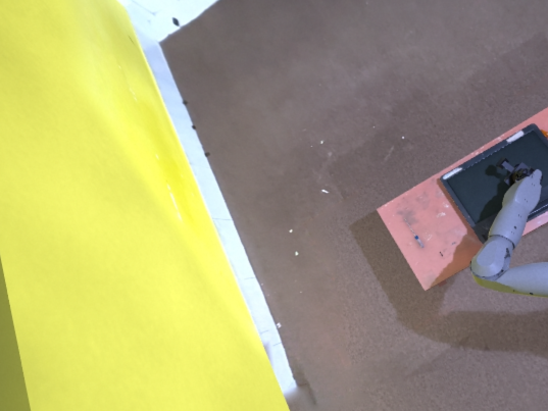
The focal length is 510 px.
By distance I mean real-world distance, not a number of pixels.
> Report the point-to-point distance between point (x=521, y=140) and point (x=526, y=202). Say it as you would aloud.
Forty-seven centimetres
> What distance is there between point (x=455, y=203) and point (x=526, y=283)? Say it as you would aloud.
Sixty-four centimetres
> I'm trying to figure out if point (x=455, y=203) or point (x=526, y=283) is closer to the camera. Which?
Point (x=526, y=283)
